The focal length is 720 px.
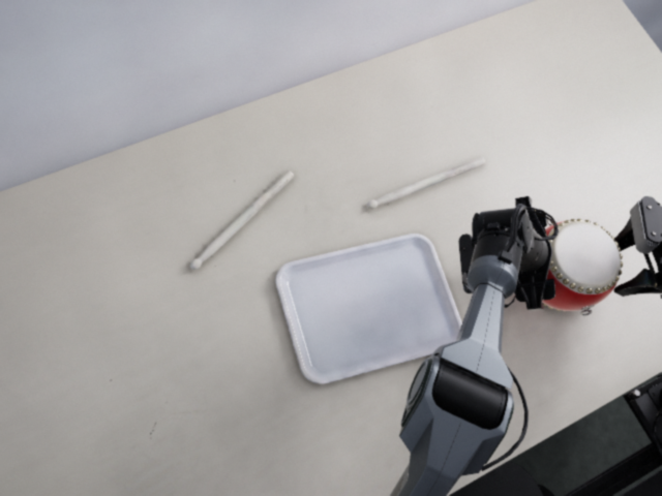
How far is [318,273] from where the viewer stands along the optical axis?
1120mm

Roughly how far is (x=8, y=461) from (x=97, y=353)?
0.18 m

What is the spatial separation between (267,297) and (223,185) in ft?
0.66

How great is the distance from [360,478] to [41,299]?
52.9 centimetres

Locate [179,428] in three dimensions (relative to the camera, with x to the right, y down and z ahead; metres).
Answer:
(-0.213, 0.254, 1.008)

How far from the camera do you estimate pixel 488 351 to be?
748mm

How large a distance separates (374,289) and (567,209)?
1.236ft

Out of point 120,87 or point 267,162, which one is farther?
point 267,162

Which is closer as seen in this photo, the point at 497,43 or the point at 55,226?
the point at 55,226

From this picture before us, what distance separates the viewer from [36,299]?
1.05 metres

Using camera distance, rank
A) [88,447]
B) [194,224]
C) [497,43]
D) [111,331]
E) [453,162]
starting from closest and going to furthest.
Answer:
[88,447] < [111,331] < [194,224] < [453,162] < [497,43]

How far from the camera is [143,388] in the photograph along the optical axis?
102.1 cm

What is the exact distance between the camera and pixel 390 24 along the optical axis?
1.22 meters

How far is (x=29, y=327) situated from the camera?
1.03 metres

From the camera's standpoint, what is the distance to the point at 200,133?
1.19 metres

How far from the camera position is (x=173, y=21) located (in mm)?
944

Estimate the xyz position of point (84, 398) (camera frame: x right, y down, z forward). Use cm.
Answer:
(-34.6, 21.1, 100.5)

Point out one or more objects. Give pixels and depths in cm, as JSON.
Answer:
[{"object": "drumstick", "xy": [248, 215], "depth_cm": 112.8}, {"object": "white tray", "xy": [365, 320], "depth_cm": 110.2}]
